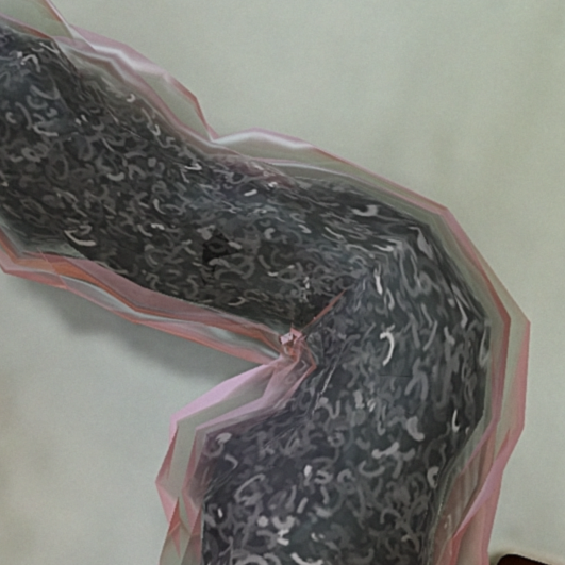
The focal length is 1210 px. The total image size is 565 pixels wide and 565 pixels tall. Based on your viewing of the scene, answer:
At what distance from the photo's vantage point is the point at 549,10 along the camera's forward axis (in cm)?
16.6

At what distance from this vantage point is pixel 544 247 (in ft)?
0.553

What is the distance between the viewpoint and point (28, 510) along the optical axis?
0.575ft

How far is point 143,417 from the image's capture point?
174 millimetres

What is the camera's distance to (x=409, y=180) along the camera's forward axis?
0.170m

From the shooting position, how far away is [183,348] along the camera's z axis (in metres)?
0.173

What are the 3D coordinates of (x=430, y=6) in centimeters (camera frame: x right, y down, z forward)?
(2.1, -3.9, 16.8)

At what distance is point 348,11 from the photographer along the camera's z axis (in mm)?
169

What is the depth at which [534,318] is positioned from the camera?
169 mm

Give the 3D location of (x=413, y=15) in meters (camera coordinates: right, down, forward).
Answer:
(0.018, -0.038, 0.168)

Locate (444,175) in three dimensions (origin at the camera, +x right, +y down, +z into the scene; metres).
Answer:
(0.023, -0.015, 0.169)

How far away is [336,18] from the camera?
0.556 feet
